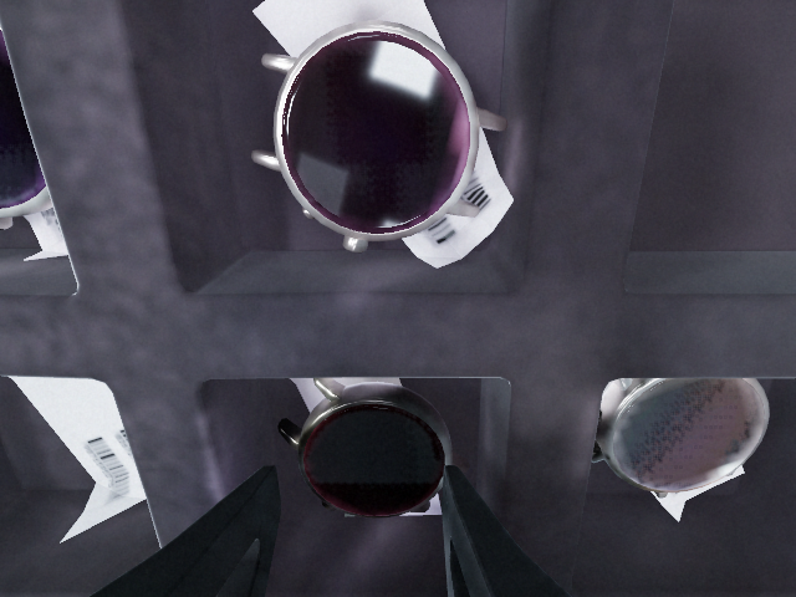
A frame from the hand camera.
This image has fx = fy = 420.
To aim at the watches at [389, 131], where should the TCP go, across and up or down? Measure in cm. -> 0.7 cm to the right and 7.8 cm up, then it's aligned.
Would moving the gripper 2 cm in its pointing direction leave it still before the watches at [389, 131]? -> No.
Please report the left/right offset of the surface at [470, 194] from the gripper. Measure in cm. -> I'd say 2.5 cm to the right.
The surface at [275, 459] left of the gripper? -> Yes.
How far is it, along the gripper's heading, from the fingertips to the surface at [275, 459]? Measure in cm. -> About 2.0 cm along the axis.
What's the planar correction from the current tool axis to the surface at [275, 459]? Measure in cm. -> To center the surface at [275, 459] on the tool axis, the gripper moves 2.7 cm to the left and 1.0 cm down.
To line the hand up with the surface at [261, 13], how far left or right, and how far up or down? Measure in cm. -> About 1.7 cm to the left and 9.8 cm up.
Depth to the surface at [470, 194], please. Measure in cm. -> I'd estimate 9.2 cm.
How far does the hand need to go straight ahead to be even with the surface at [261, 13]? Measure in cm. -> Roughly 1.6 cm ahead of the tips.
